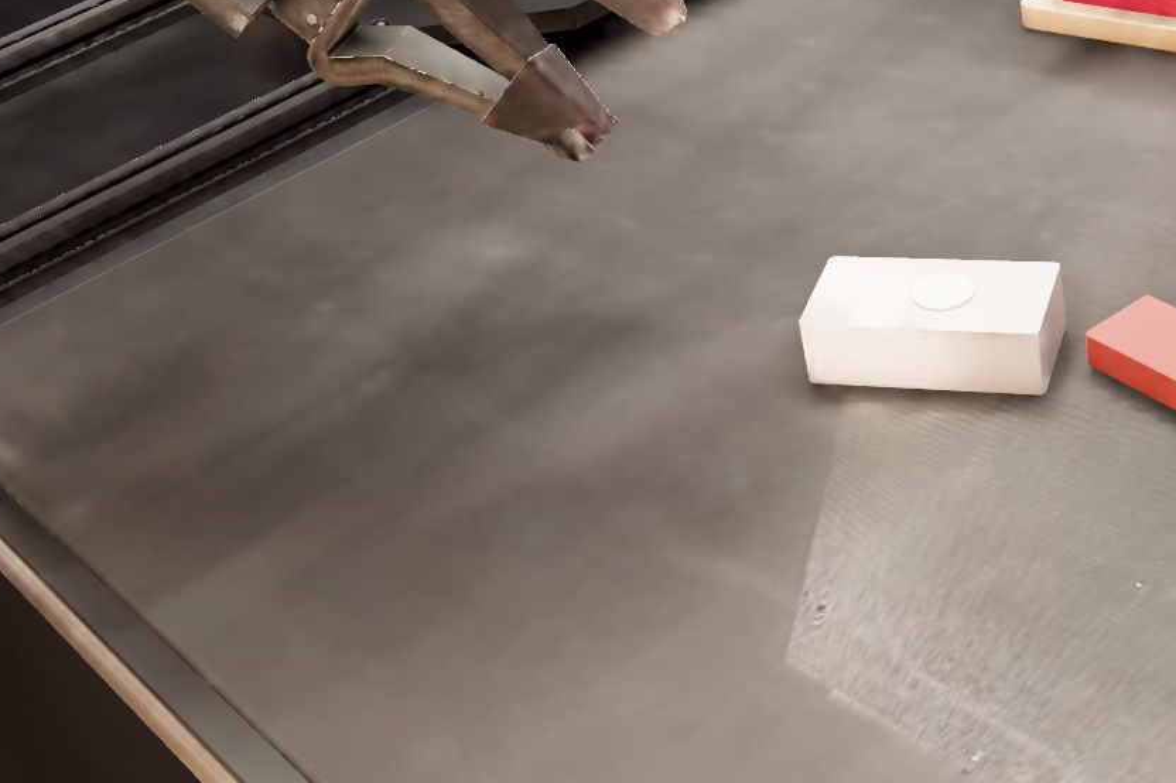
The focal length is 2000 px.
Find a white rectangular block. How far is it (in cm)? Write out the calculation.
Location: (973, 304)
Edge pixels: (798, 321), (1065, 328)
Size in pixels = √((1065 − 798)² + (328 − 321)²) = 267 px
Physical size ≈ 7.5 cm
Depth = focal length × physical size ÷ size in pixels = 2000 × 7.5 ÷ 267 = 56.2 cm
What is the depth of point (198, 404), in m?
0.62
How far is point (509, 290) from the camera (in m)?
0.65
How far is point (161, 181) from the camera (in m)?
0.73
